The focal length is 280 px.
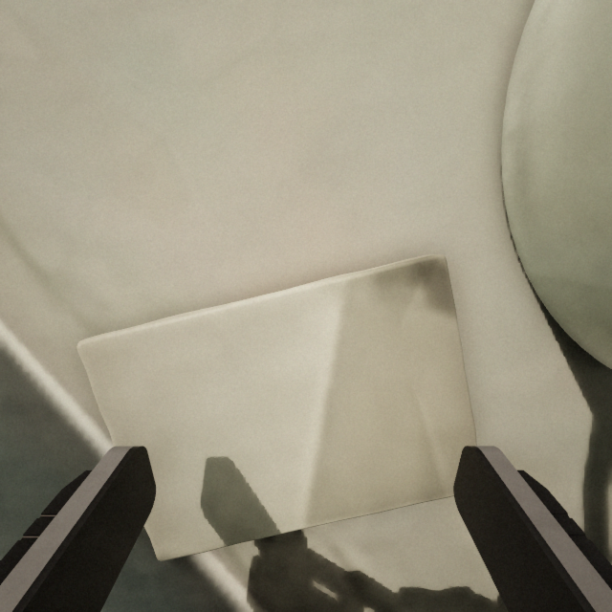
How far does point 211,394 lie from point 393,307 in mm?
69

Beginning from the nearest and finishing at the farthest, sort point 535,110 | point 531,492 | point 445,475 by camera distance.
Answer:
point 531,492 → point 535,110 → point 445,475

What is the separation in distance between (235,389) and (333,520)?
2.48 inches

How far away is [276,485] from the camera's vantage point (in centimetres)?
10.3

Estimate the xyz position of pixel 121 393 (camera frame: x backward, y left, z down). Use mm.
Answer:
(-97, 64, 30)

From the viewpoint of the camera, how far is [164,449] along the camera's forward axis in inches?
3.96

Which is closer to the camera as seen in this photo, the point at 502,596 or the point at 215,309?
the point at 502,596

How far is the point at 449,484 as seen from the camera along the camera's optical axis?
10.4 centimetres

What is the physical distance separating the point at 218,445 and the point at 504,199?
134mm

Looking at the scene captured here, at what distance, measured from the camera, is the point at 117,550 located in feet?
0.209

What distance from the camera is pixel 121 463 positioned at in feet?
0.219

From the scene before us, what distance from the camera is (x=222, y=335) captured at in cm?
9.4

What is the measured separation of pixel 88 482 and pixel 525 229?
0.462 ft

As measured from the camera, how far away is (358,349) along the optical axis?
95mm

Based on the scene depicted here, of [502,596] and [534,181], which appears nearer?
[502,596]

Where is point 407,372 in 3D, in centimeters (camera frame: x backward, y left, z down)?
(-9.7, -3.5, 2.3)

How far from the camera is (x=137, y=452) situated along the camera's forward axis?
2.81 inches

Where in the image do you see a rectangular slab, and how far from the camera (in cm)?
[360, 413], 9.9 cm
